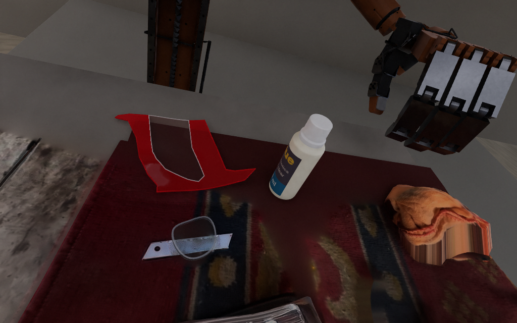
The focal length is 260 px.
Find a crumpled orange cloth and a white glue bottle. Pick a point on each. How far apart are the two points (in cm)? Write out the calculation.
Crumpled orange cloth: pixel (426, 238), depth ≈ 39.8 cm
White glue bottle: pixel (286, 177), depth ≈ 37.3 cm
Gap in the image plane ≈ 23.4 cm
Depth gap = 39.8 - 37.3 = 2.5 cm
Straight-line distance = sqrt(gap in the image plane^2 + depth gap^2) = sqrt(23.4^2 + 2.5^2) = 23.5 cm
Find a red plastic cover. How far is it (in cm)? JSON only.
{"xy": [200, 167], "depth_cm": 40.0}
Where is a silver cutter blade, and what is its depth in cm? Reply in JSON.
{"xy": [154, 249], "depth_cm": 29.8}
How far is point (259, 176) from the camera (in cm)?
42.9
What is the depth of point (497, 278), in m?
0.435
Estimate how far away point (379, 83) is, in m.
0.498
